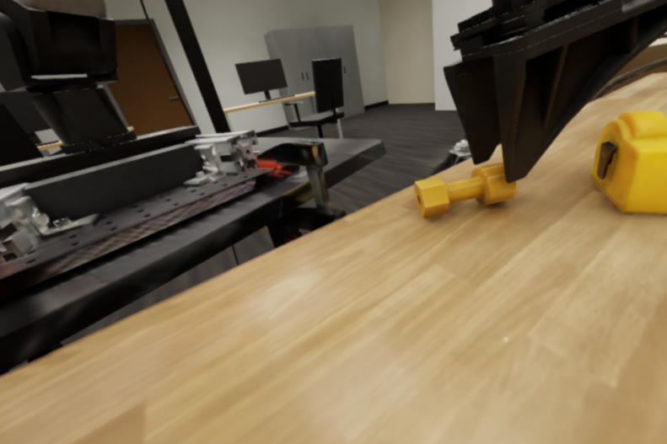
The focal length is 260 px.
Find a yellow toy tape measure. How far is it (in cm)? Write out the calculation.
Location: (632, 162)
Edge pixels: (628, 212), (662, 112)
Apparent size = √((662 - 628)² + (212 - 112)²) = 106 px
Physical size ≈ 6.4 cm
Depth = focal length × physical size / apparent size = 260 × 6.4 / 106 = 15.7 cm
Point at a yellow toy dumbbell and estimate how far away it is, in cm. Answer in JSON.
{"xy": [496, 187], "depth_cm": 18.6}
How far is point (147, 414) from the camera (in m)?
0.103
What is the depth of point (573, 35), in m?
0.121
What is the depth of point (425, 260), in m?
0.157
